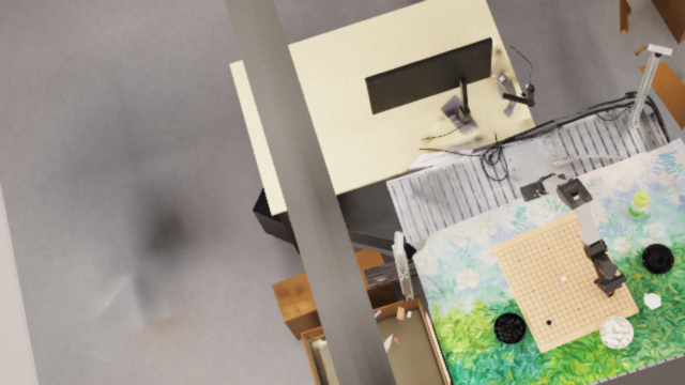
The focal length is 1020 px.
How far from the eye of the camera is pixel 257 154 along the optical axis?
4622 mm

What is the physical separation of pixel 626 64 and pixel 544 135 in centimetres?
114.8

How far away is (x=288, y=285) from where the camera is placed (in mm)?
4679

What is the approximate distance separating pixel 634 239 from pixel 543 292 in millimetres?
444

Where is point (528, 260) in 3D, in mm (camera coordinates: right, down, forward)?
(774, 283, 4256)

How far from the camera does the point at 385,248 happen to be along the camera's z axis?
13.217 ft

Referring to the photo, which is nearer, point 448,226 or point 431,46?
point 448,226

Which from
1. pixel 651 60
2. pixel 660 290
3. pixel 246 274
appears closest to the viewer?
pixel 651 60

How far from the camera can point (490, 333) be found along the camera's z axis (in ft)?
13.689

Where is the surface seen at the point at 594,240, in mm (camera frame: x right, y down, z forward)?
(983, 186, 3982)

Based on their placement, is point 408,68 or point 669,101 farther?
point 669,101

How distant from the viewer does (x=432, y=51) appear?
15.426ft

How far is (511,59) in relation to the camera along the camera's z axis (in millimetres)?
5405

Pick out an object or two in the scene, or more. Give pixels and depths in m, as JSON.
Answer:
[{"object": "desk monitor", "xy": [434, 70], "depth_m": 4.132}, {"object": "green tea bottle", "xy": [637, 210], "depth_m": 4.169}]

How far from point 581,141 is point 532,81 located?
1.004 m

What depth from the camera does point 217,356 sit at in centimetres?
503.2

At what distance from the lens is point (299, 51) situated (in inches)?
188.13

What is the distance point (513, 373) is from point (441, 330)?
1.097 feet
